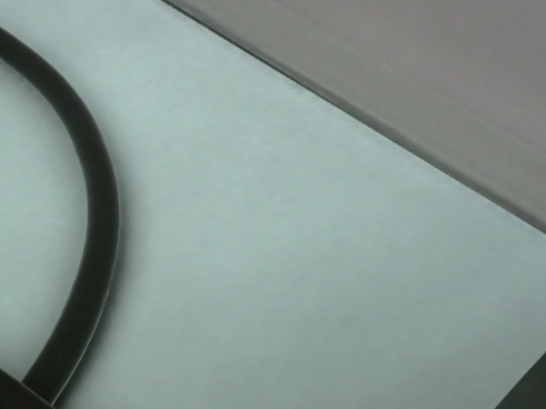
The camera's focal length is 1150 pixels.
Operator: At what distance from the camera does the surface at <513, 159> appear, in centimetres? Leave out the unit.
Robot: 25.1
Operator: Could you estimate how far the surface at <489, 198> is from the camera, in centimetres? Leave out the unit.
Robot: 24.1
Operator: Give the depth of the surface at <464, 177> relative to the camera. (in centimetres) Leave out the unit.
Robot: 24.6
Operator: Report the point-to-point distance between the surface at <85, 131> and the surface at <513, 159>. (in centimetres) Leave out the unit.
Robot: 9.3
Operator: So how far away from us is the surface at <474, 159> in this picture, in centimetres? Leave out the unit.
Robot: 25.1
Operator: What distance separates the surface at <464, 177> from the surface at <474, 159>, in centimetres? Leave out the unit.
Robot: 0.7
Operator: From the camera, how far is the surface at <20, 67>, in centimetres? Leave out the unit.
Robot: 24.0
